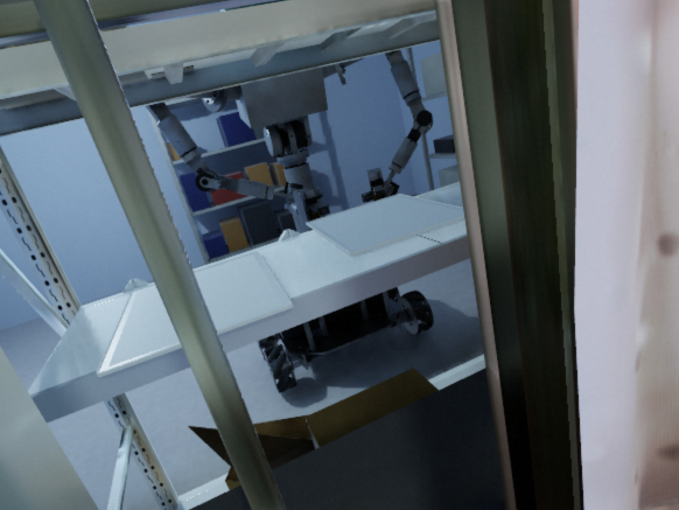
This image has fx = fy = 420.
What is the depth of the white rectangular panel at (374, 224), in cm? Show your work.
Actual size ≈ 30.6 cm
Edges: (327, 239), (446, 203)
Size in pixels = √((446 − 327)² + (239 − 203)²) = 124 px
Distance from the camera = focal length × actual size / size in pixels = 420 × 30.6 / 124 = 103.6 cm
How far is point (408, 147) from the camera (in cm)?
149.6
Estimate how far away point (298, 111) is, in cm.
148.7
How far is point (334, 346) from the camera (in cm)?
165.1
